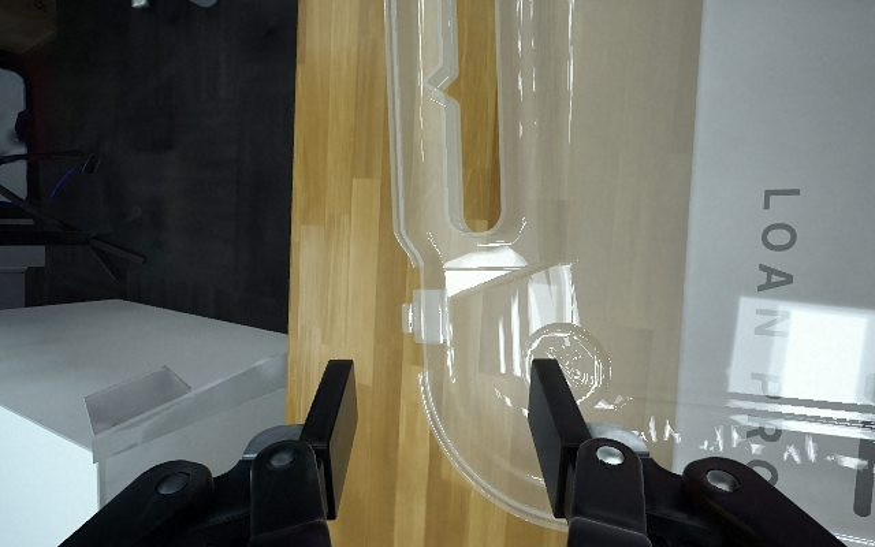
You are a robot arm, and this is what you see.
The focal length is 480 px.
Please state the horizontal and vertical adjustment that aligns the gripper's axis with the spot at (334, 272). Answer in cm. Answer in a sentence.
In the gripper frame, pointing the fingers straight at the spot at (334, 272) calls for a shift of 8.6 cm to the left and 5.2 cm down.

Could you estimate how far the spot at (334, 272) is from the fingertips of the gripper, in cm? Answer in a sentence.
The spot at (334, 272) sits 26.5 cm from the gripper's fingertips.

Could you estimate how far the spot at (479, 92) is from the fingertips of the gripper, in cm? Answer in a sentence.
The spot at (479, 92) sits 23.8 cm from the gripper's fingertips.

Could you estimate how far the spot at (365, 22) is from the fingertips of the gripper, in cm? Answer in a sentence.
The spot at (365, 22) sits 31.8 cm from the gripper's fingertips.

